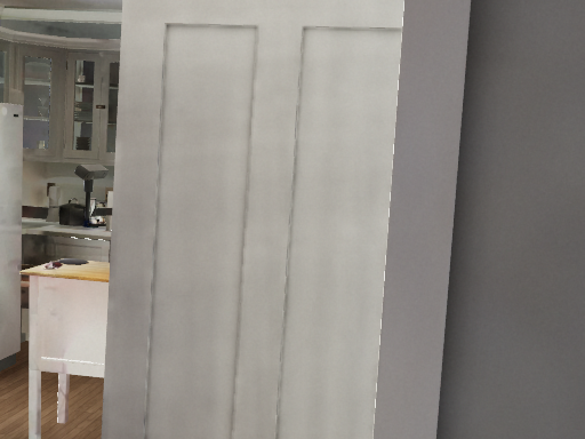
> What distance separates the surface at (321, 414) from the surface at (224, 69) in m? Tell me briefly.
Roughly 0.80 meters in a straight line.
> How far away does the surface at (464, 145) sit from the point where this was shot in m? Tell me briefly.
1.16 meters, roughly.
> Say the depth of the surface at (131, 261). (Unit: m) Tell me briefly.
Roughly 1.86 meters.
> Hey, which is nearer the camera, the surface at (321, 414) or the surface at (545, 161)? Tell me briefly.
Pretty sure it's the surface at (545, 161).
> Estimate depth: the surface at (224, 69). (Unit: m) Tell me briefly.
Depth: 1.77 meters.
